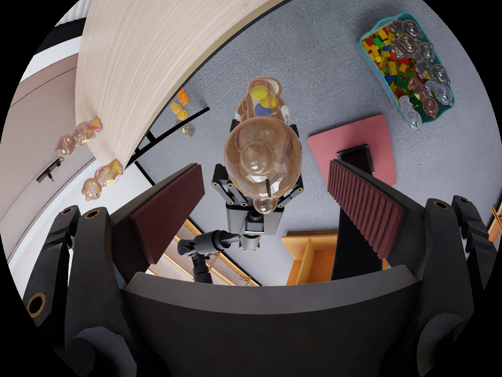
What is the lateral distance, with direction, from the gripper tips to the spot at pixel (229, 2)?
3.9 cm left
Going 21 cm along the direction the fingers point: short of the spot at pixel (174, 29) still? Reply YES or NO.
NO
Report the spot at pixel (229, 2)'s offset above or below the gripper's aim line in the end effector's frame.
18.9 cm up
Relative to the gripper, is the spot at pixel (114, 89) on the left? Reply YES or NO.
YES
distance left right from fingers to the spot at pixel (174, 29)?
12.5 cm left
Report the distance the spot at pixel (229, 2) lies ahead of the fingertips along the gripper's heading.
approx. 6.7 cm
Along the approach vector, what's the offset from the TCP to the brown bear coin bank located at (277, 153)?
approx. 0.6 cm
